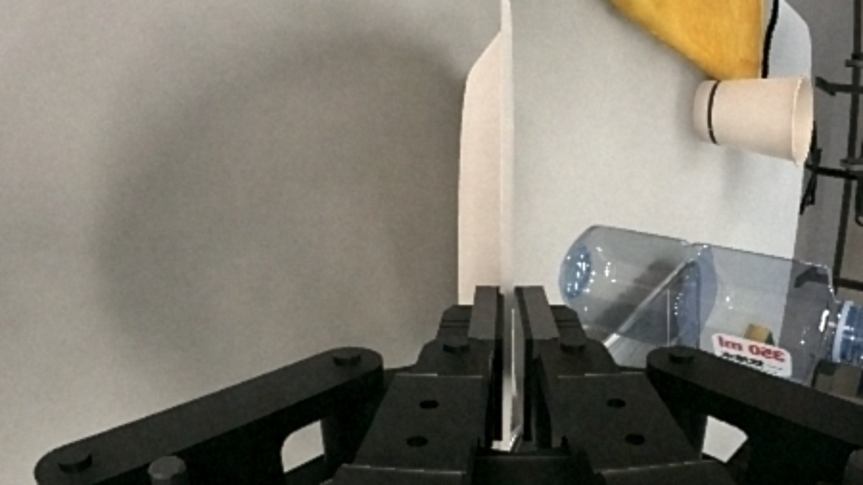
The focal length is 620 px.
[request] how far the yellow towel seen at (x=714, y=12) from gripper fingers
Give it in m. Just the number.
[reply] 0.411
[request] Before grasping, in my camera's picture, do I need to go up or down to point straight at the white paper cup?
[reply] up
[request] Which direction and how far sideways to align the fingertips with the white paper cup in m?
[reply] right: 0.187
[request] Along the gripper's forward direction, how far do the fingertips have left to the white paper cup in m? Just the number.
[reply] 0.328
